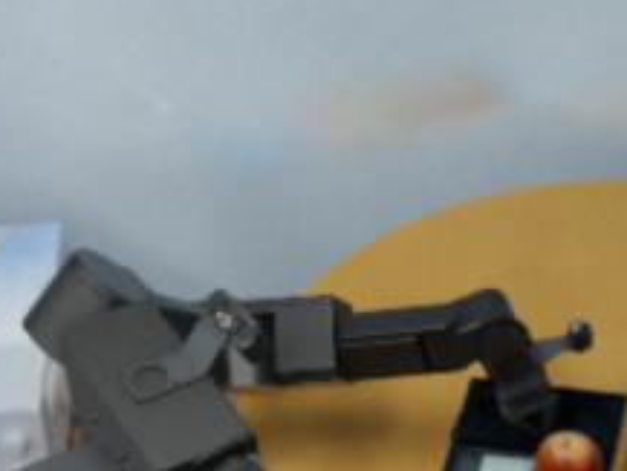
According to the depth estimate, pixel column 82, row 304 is 2.69 m from the camera.
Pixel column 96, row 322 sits 2.65 m from the camera.
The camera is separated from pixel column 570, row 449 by 2.98 m.
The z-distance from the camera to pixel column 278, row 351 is 3.01 m.
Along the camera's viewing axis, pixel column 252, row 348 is 2.55 m out.
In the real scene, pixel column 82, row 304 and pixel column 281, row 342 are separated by 0.39 m, point to point.
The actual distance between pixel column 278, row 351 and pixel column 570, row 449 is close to 0.37 m.
